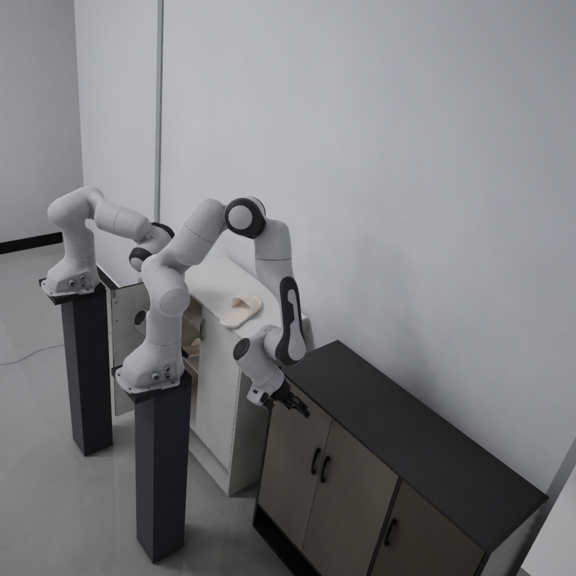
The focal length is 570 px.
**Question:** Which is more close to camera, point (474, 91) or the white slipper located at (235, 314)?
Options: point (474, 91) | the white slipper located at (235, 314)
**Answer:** point (474, 91)

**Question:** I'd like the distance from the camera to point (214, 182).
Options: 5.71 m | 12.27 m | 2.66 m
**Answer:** 2.66 m

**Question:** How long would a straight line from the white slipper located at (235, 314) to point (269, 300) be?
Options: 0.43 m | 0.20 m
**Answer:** 0.20 m

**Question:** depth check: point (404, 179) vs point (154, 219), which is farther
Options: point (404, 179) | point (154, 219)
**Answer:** point (154, 219)

